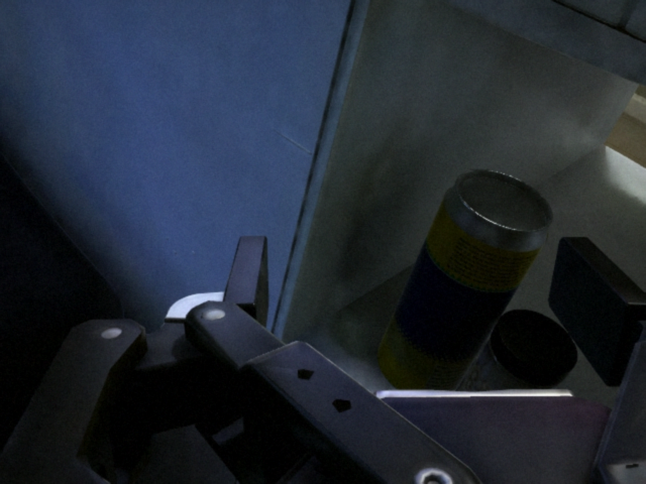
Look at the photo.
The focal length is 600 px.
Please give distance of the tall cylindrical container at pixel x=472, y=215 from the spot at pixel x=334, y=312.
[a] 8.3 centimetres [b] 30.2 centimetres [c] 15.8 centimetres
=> c
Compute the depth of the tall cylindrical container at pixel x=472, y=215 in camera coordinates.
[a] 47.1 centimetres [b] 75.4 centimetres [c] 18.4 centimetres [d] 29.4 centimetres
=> d
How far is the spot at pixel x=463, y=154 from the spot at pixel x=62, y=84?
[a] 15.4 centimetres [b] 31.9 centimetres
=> b
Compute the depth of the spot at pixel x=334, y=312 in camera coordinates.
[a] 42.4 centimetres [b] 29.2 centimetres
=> a
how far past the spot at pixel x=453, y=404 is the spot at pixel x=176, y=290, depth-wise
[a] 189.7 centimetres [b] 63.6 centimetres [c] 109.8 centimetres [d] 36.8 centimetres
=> d
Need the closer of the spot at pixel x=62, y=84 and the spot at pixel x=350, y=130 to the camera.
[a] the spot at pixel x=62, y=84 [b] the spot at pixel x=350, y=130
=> b
